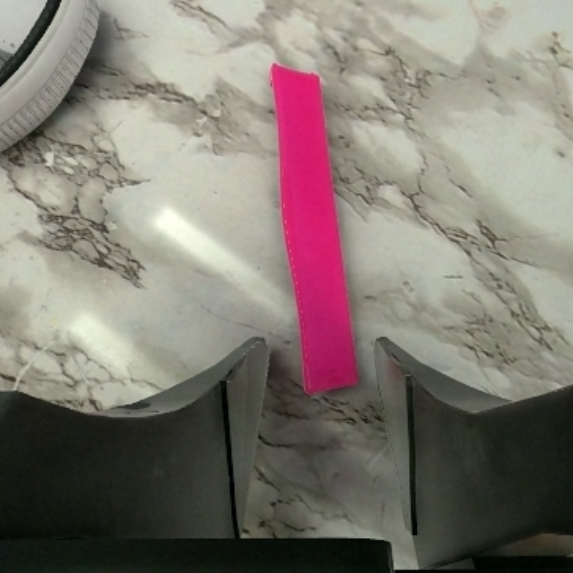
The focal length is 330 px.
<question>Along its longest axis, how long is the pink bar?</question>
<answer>around 157 millimeters</answer>
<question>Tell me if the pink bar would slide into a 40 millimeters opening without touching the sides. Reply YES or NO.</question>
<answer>YES</answer>
